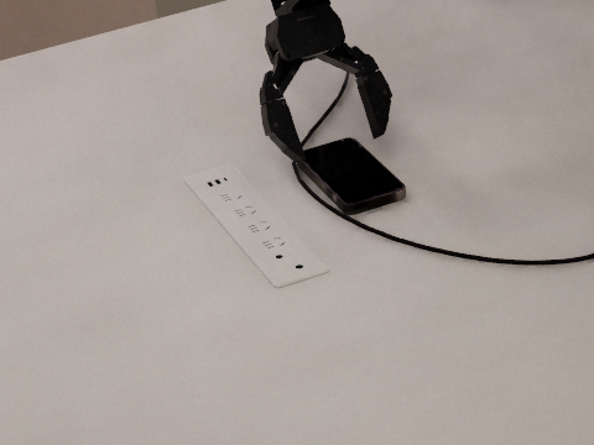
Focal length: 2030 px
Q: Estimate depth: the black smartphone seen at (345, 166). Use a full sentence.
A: From the lens, the black smartphone seen at (345, 166) is about 7.7 ft away.
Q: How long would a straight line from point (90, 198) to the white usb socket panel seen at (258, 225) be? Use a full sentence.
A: The actual distance between point (90, 198) and the white usb socket panel seen at (258, 225) is close to 0.7 ft.
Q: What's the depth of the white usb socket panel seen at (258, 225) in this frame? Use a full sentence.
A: Relative to the camera, the white usb socket panel seen at (258, 225) sits at a depth of 7.5 ft.
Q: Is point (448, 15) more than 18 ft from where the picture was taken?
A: no
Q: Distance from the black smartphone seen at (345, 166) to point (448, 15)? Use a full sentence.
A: In the real scene, point (448, 15) and the black smartphone seen at (345, 166) are separated by 1.5 ft, point to point.
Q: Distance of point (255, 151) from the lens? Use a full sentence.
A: The distance from the camera to point (255, 151) is 8.0 ft.
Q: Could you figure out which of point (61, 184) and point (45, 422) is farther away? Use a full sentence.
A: Of point (61, 184) and point (45, 422), the one with the larger depth is point (61, 184).
